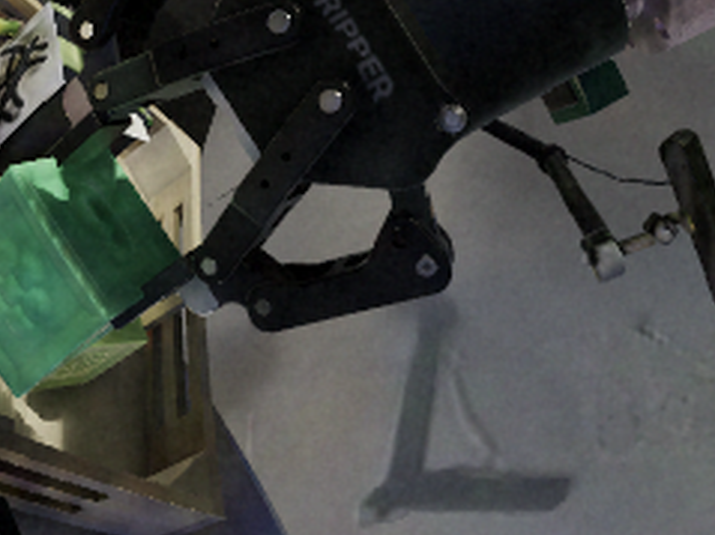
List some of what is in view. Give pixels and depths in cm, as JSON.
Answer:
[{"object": "green block", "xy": [46, 258], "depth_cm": 16.0}]

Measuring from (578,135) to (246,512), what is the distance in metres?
1.060

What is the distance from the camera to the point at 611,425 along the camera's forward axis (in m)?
0.747

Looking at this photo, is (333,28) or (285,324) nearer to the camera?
(333,28)

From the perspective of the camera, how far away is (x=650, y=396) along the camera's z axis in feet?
2.434

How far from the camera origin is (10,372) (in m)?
0.173

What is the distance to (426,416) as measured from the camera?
3.072 feet

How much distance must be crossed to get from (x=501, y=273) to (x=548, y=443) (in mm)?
356

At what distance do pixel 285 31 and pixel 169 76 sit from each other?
3.4 cm

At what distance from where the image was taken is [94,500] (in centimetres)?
24.1

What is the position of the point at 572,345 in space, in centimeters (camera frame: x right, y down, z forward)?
(32.2, 11.3, 87.0)

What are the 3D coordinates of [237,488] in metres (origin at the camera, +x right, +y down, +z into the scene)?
(-0.083, 0.148, 0.390)

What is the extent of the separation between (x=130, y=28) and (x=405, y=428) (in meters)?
0.853

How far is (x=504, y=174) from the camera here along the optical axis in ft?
4.060

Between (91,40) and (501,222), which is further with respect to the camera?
(501,222)

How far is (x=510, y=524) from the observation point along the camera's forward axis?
0.735 meters

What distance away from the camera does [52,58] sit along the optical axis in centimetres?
29.6

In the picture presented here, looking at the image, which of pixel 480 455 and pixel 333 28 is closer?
pixel 333 28
